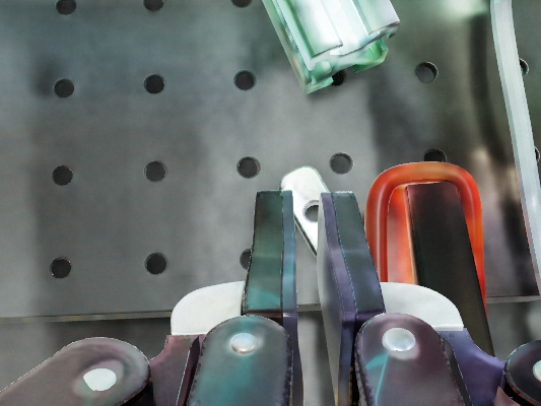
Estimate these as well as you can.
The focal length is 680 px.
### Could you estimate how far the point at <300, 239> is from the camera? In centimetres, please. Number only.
18.3

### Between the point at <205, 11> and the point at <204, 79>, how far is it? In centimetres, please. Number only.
2.1

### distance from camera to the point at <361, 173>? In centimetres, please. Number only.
18.6

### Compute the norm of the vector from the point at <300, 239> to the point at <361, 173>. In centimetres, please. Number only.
2.5

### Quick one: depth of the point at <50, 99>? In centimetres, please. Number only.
19.2

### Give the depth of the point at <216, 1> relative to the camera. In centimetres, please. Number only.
19.8

